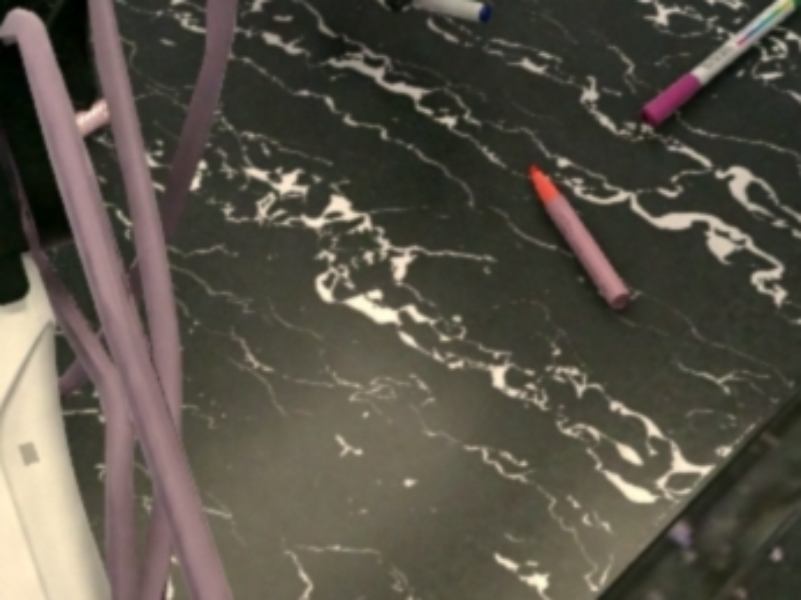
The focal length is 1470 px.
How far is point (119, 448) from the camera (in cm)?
35.0
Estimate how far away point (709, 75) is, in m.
0.818
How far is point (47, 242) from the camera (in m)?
0.381
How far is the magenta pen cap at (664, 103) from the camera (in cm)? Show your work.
Physical size ≈ 4.0 cm
Endpoints: (643, 122), (696, 77)
Apparent size = √((696 - 643)² + (122 - 77)²) = 70 px
Depth = focal length · physical size / apparent size = 1470 · 4.0 / 70 = 84.0 cm
